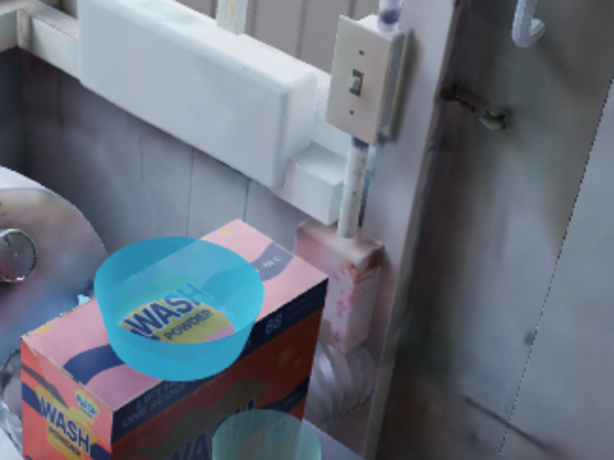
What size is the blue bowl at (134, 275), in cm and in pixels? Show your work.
True size ~ 11.4 cm
Edges: (99, 308), (260, 308)
Size in the image = 260 - 99 = 161 px
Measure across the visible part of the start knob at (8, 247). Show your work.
True size ~ 4.7 cm
Edges: (8, 229), (8, 281)
Size in the image = 281 - 229 = 52 px
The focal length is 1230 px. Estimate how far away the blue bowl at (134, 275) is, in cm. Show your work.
Depth = focal length * true size / size in the image = 1230 * 11.4 / 161 = 87.1 cm
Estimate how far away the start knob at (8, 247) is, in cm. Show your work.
Depth = focal length * true size / size in the image = 1230 * 4.7 / 52 = 111.2 cm
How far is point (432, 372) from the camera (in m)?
1.227
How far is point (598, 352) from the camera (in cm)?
107.7
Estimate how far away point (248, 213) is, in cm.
128.1
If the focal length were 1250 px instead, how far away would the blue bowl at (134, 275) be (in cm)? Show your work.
Depth = focal length * true size / size in the image = 1250 * 11.4 / 161 = 88.5 cm
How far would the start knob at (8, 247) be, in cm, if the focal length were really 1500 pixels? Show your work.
Depth = focal length * true size / size in the image = 1500 * 4.7 / 52 = 135.6 cm
